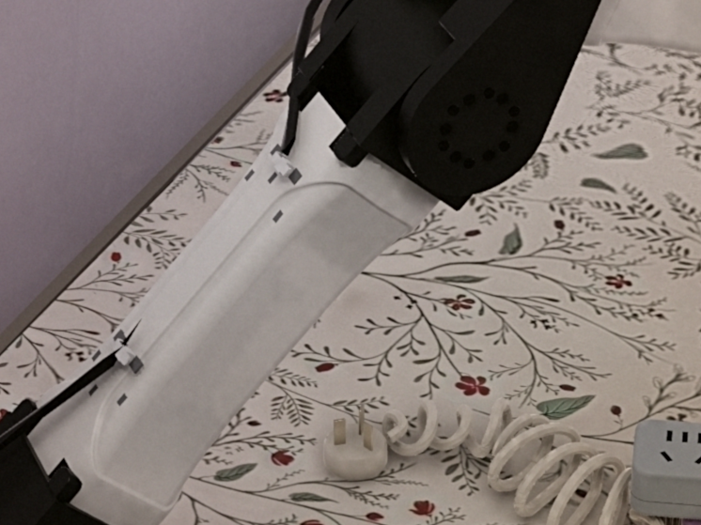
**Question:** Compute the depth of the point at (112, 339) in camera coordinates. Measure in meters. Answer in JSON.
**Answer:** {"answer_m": 1.197}

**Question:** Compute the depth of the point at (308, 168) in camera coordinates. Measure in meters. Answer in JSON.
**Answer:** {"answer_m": 1.153}

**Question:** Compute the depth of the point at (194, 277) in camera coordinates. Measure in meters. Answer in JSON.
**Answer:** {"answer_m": 1.173}

